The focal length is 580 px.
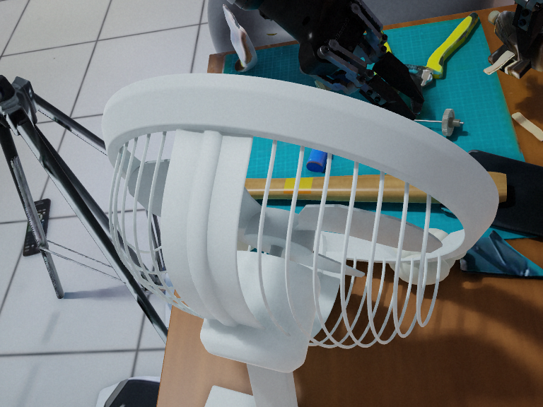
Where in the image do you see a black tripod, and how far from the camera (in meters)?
[12, 116], 0.679 meters

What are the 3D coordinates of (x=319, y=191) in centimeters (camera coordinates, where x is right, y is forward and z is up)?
(4.5, 53.1, 1.1)

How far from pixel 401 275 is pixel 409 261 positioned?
0.020m

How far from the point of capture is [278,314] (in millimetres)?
337

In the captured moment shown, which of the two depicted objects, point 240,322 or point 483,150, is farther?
point 483,150

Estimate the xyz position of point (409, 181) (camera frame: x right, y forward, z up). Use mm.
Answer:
(69, 288, 11)

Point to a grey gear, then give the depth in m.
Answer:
(450, 121), 0.551 m

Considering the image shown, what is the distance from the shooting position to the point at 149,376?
36.38 inches

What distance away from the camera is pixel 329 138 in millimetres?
271

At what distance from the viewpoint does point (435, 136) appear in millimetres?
282

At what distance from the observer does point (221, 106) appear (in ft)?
0.910

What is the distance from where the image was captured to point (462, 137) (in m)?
0.560

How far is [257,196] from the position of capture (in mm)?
554

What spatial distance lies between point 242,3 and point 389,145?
285 mm

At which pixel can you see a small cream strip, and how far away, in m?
(519, 118), 0.558 m

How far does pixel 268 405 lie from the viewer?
0.416m

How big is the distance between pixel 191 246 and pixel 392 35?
0.483 m

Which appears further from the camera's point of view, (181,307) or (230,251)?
(181,307)

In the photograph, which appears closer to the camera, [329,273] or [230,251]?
[230,251]

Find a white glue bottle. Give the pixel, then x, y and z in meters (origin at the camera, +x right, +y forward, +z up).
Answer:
(242,41), at (-0.033, 0.660, 0.186)

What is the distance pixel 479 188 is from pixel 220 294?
5.83 inches

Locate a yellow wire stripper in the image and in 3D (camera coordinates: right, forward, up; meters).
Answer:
(435, 66), at (0.174, 0.612, 0.145)
